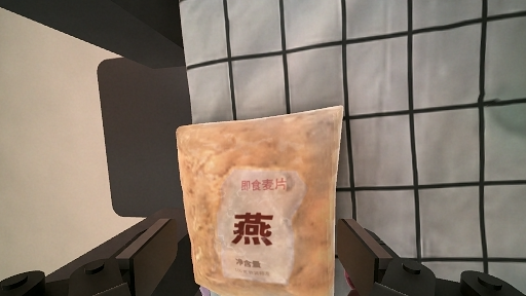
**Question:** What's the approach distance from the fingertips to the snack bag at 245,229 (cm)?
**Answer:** 1.0

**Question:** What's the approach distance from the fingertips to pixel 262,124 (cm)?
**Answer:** 2.1

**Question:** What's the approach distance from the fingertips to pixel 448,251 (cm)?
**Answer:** 1.7

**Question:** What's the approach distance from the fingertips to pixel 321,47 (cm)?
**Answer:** 3.1

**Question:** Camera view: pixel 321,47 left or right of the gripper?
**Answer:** right

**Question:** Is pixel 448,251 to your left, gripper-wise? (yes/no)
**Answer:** No.

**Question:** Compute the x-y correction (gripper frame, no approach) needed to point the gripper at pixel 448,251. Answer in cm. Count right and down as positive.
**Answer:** (12.3, 2.2)

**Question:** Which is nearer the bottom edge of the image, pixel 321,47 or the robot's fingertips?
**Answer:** The robot's fingertips.

